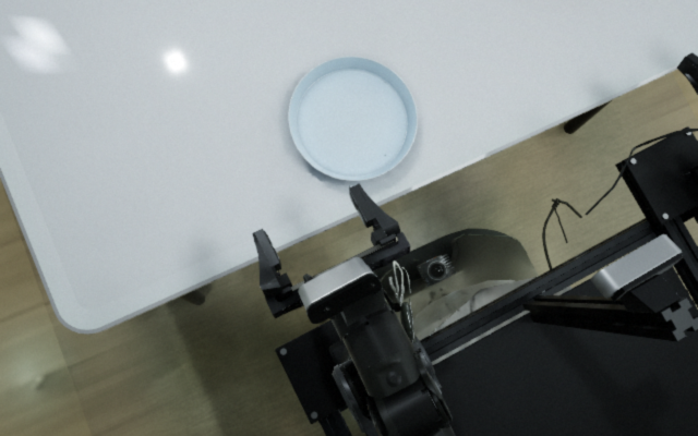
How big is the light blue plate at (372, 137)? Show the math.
Real size ≈ 18.0 cm
Opposite edges: (307, 73), (398, 164)
Size in the image = √((398 − 307)² + (164 − 73)²) = 129 px
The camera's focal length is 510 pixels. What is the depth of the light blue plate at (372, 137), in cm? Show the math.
Depth = focal length × real size ÷ size in the image = 510 × 18.0 ÷ 129 = 71.2 cm
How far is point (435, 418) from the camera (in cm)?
44.5
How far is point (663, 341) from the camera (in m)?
0.766
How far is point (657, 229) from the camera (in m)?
0.787
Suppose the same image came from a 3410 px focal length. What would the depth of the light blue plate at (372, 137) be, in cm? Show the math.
Depth = focal length × real size ÷ size in the image = 3410 × 18.0 ÷ 129 = 475.8 cm
